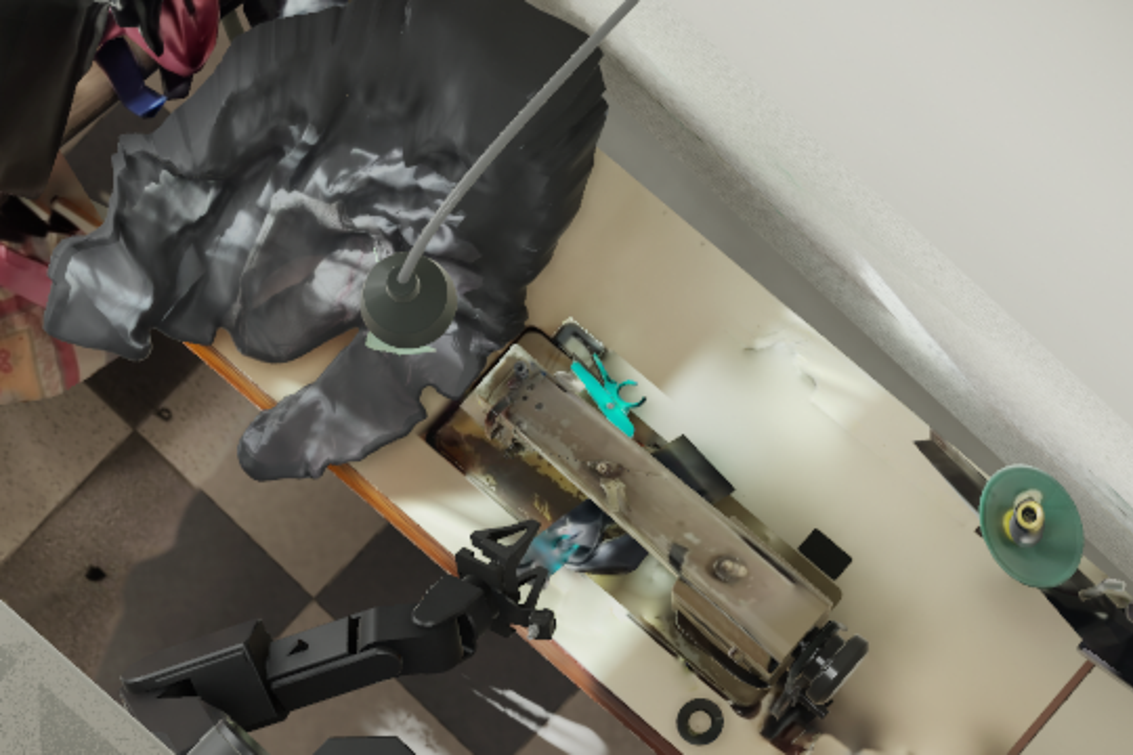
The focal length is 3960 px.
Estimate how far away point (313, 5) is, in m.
4.678
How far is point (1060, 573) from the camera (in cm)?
448.3
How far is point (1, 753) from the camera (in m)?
2.687
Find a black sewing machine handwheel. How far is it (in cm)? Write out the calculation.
Position in the image: (825, 676)
Endpoints: (805, 695), (857, 634)
Size in pixels = sqrt((857 - 805)^2 + (695 - 634)^2) = 80 px
True size: about 8.9 cm
Distance = focal length * true size / size in pixels = 3960 * 8.9 / 80 = 440.6 cm
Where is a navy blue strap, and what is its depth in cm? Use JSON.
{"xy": [124, 68], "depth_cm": 467.2}
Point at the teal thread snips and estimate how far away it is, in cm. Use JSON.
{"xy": [580, 368], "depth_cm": 461.2}
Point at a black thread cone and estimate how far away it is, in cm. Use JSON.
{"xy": [1031, 531], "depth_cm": 438.8}
